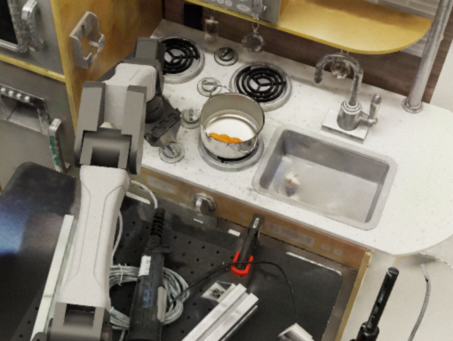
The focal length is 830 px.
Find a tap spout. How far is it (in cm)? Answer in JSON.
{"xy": [359, 73], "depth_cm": 156.0}
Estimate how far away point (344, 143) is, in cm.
167.0
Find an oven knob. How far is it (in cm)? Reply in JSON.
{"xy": [202, 207], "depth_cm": 163.9}
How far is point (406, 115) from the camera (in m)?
1.716
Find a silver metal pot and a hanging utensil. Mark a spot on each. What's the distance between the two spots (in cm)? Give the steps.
Silver metal pot: pixel (242, 118), depth ≈ 168.2 cm
Hanging utensil: pixel (250, 41), depth ≈ 173.2 cm
Difference across the image ≈ 16.7 cm
Depth difference = 173.2 - 168.2 = 5.0 cm
Total distance = √(difference across the image² + depth difference²) = √(16.7² + 5.0²) = 17.4 cm
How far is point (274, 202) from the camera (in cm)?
159.3
